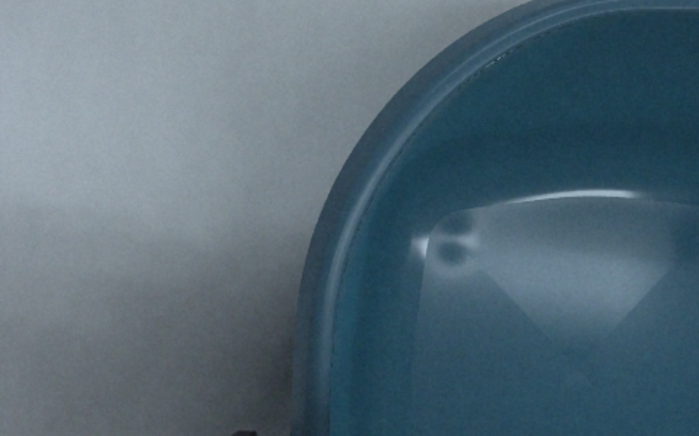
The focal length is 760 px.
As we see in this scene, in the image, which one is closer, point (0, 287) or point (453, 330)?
point (0, 287)

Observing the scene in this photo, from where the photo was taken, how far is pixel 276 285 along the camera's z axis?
15.7 cm

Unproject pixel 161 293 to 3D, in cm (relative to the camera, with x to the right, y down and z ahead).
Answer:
(-3.7, 1.5, 15.2)

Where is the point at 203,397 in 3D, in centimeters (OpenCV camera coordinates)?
(-3.0, 3.7, 15.7)

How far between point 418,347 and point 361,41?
66 mm

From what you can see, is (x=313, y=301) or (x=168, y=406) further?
(x=168, y=406)

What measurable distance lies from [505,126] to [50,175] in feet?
0.283

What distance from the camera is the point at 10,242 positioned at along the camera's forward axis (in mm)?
144

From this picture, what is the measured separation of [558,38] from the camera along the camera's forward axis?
0.098 meters

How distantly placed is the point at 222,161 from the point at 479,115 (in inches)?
2.02

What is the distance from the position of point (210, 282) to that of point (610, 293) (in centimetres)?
9.0

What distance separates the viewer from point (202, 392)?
15.7cm

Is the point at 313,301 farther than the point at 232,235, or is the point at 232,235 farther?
the point at 232,235

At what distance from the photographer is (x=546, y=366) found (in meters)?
0.171

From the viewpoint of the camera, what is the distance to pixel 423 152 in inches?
5.79

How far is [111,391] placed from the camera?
0.152 meters

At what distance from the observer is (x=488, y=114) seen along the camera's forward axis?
0.134 metres

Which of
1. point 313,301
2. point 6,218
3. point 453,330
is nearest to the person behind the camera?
point 313,301

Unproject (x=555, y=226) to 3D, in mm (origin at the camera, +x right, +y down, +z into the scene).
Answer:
(46, 2, 167)

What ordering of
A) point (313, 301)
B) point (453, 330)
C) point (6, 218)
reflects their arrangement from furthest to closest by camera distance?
point (453, 330) > point (6, 218) > point (313, 301)

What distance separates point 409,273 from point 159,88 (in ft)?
0.204

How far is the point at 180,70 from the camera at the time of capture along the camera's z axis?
14.6 cm
